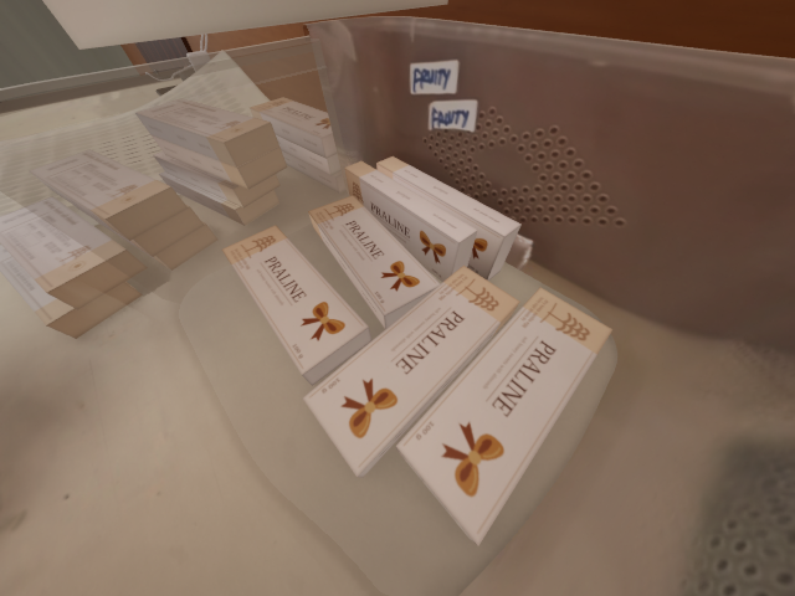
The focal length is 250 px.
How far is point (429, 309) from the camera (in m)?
0.181
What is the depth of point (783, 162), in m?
0.110
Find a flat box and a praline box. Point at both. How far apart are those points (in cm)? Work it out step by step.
Flat box: pixel (287, 278), depth: about 20.2 cm
Praline box: pixel (347, 405), depth: about 14.3 cm
Difference in the image plane: about 9.8 cm
Depth difference = 20.2 - 14.3 = 5.9 cm
Straight-line distance = sqrt(difference in the image plane^2 + depth difference^2) = sqrt(9.8^2 + 5.9^2) = 11.4 cm
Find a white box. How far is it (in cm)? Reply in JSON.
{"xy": [486, 255], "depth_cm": 20.4}
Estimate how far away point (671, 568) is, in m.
0.073
